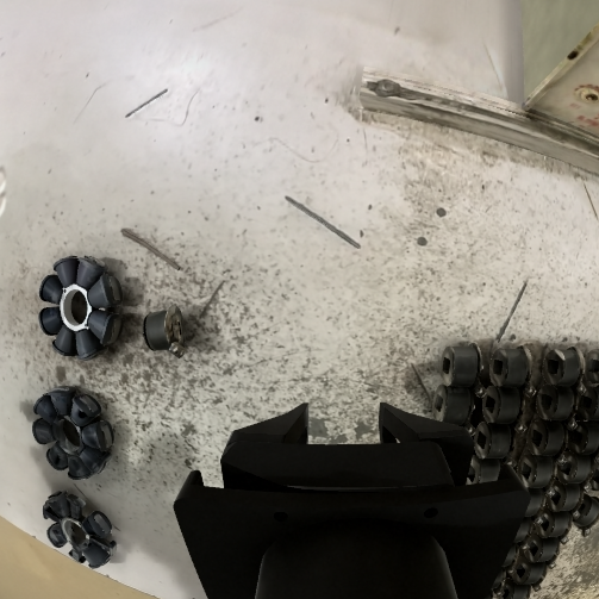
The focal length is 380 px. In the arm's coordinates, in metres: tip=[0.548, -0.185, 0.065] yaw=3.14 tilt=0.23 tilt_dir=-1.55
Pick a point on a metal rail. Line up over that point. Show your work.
Metal rail: pixel (403, 98)
Where the gripper would land: (340, 377)
Error right in the image ≈ 0.051 m
Error up in the image ≈ 0.217 m
Image right, in the arm's axes = (cos(yaw), sin(yaw)) = (cos(3.14), sin(3.14)) = (-1.000, 0.002)
Image up, in the arm's axes = (-sin(yaw), cos(yaw)) = (-0.002, -1.000)
Move = error right × image right + error up × image up = 0.051 × (-1.000, 0.002) + 0.217 × (-0.002, -1.000) = (-0.051, -0.217) m
Goal = tip + move = (0.548, -0.185) + (-0.051, -0.217) = (0.497, -0.402) m
Length of the move = √((-0.051)² + (-0.217)²) = 0.223 m
Lined up before moving (within 0.02 m)? 0.223 ≥ 0.02, so no
